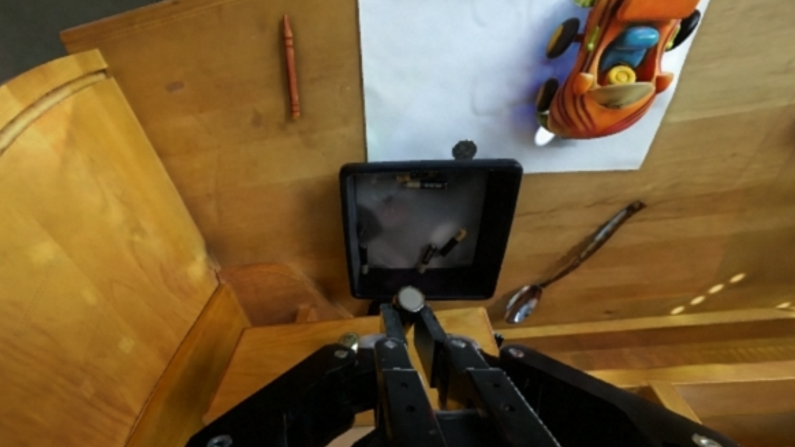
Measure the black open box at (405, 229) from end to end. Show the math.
Real span: about 17.1 cm
Opposite edges: (343, 229), (510, 229)
Apparent span = 510 - 343 = 167 px
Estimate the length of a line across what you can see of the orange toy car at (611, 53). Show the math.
Real span: about 9.3 cm
Opposite edges: (559, 26), (670, 83)
Apparent span = sqrt((670 - 559)^2 + (83 - 26)^2) = 125 px
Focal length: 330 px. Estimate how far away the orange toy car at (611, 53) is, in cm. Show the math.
Distance from the camera = focal length * real span / apparent span = 330 * 9.3 / 125 = 24.6 cm
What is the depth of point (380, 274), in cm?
43.4
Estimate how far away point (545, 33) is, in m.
0.284
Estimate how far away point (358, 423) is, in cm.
22.1
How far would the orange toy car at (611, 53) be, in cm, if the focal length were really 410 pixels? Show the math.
Distance from the camera = focal length * real span / apparent span = 410 * 9.3 / 125 = 30.5 cm
